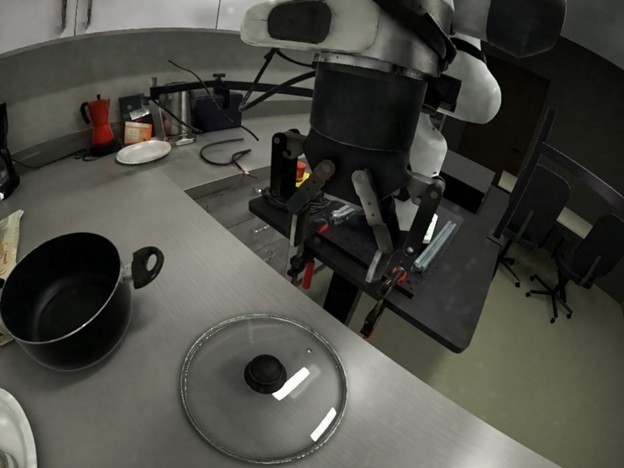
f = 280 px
How far is the white plate at pixel (153,150) located from the black cooking pot at pixel (75,322)? Answer in a sentence.

Between the white plate at pixel (153,150) and the black cooking pot at pixel (75,322), the distance is 82.3 centimeters.

Looking at this photo, what's the depth of pixel (261,5)? Tell me briefly.

Pixel (261,5) has a depth from the camera of 9.8 centimeters.

how far is the glass pot lid at pixel (290,369) from the red moka pot at pixel (100,124) in real life
Answer in a sentence.

The distance from the red moka pot at pixel (100,124) to the glass pot lid at pixel (290,369) is 112.5 centimeters.

